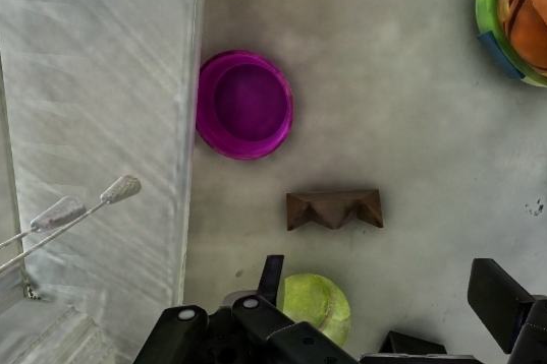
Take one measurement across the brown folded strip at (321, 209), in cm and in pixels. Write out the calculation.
Physical size ≈ 6.3 cm
Opposite edges: (287, 211), (380, 207)
Apparent size = √((380 - 287)² + (211 - 207)²) = 93 px
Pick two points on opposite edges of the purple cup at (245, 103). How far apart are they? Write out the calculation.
Physical size ≈ 5.8 cm
Opposite edges: (241, 160), (249, 51)
Apparent size = √((249 - 241)² + (160 - 51)²) = 109 px
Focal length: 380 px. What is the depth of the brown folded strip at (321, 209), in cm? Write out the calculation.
Distance from the camera = focal length · physical size / apparent size = 380 · 6.3 / 93 = 25.7 cm
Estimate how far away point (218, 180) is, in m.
0.262
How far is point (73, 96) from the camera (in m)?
0.174
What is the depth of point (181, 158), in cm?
18.4
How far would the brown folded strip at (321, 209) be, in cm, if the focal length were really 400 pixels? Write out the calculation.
Distance from the camera = focal length · physical size / apparent size = 400 · 6.3 / 93 = 27.1 cm
